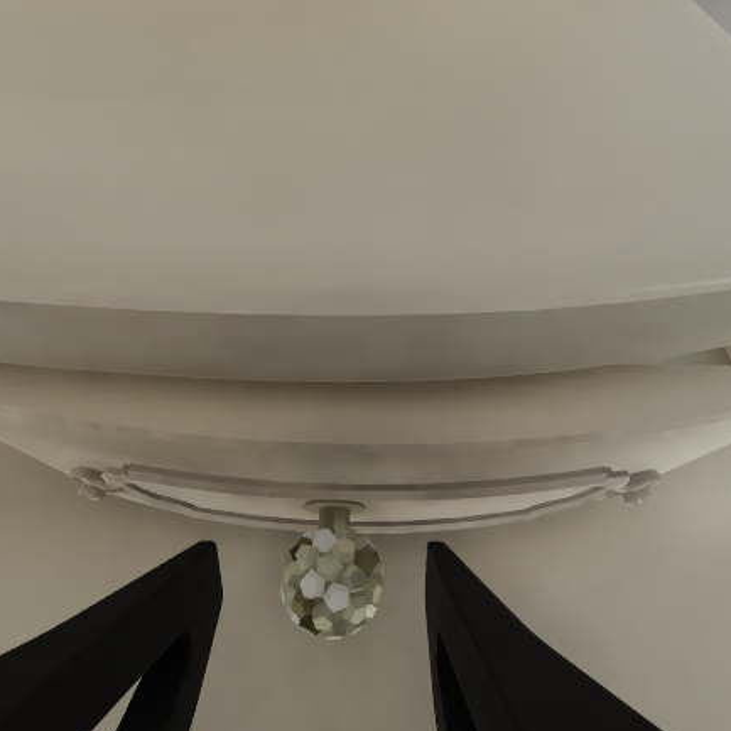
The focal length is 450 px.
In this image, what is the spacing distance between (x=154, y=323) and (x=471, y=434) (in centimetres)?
4.7

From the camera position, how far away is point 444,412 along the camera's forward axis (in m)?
0.070

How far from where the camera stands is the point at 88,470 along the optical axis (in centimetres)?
10.4

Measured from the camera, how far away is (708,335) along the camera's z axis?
0.209 ft

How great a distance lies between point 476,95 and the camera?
0.087 meters

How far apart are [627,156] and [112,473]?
0.376 feet

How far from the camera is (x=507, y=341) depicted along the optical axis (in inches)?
2.37

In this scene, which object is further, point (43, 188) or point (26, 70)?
point (26, 70)

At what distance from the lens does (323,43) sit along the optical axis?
0.335ft

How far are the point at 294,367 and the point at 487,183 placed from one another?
41 mm

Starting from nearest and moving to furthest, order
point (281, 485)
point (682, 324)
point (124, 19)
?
1. point (682, 324)
2. point (281, 485)
3. point (124, 19)

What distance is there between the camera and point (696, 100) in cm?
8.5

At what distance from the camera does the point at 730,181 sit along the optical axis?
70mm

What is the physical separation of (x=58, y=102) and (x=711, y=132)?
0.388 feet

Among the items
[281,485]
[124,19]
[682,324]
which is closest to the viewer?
[682,324]

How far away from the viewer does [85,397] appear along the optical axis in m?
0.073

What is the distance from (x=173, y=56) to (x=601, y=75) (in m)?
0.089

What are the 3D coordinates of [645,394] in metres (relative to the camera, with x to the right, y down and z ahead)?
(0.045, 0.005, 0.071)

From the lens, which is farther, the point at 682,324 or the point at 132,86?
the point at 132,86

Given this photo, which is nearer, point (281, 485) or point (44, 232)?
point (44, 232)

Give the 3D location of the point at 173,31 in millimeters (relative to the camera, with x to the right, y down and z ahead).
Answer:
(-44, -77, 106)

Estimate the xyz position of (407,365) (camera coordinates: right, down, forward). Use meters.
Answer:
(0.006, 0.000, 0.064)

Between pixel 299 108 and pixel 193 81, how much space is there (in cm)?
2.4
